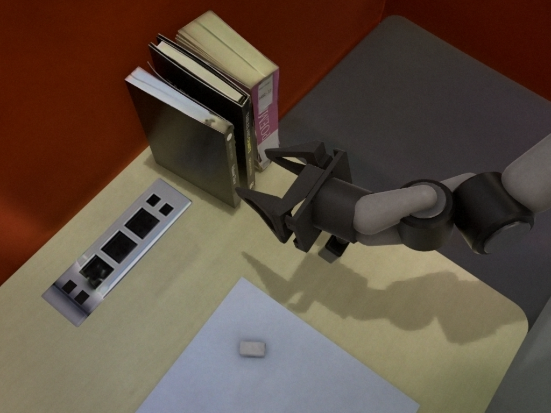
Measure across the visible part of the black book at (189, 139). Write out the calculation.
Actual span: about 16.7 cm
Edges: (130, 96), (238, 176)
Span in pixels = sqrt((238 - 130)^2 + (176 - 96)^2) = 134 px
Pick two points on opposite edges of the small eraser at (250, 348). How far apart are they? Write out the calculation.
Actual span: about 3.3 cm
Edges: (239, 348), (265, 349)
Span in pixels = sqrt((265 - 239)^2 + (349 - 348)^2) = 26 px
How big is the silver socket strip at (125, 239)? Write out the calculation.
Actual span: about 23.0 cm
Edges: (59, 311), (174, 188)
Span in pixels = sqrt((174 - 59)^2 + (311 - 188)^2) = 168 px
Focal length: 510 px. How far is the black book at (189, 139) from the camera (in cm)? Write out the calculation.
Depth = focal length * actual span / span in pixels = 510 * 16.7 / 134 = 63.6 cm
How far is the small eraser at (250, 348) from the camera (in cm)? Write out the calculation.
Depth = focal length * actual span / span in pixels = 510 * 3.3 / 26 = 64.7 cm
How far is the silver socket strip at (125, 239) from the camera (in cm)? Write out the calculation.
Depth = focal length * actual span / span in pixels = 510 * 23.0 / 168 = 69.8 cm
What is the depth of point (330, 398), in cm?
63.0
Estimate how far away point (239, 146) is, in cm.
64.6
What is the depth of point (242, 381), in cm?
63.6
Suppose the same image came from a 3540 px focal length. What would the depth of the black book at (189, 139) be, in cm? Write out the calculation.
Depth = focal length * actual span / span in pixels = 3540 * 16.7 / 134 = 441.2 cm
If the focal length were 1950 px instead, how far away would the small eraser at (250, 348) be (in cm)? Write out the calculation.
Depth = focal length * actual span / span in pixels = 1950 * 3.3 / 26 = 247.5 cm
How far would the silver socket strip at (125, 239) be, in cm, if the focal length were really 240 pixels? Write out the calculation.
Depth = focal length * actual span / span in pixels = 240 * 23.0 / 168 = 32.9 cm
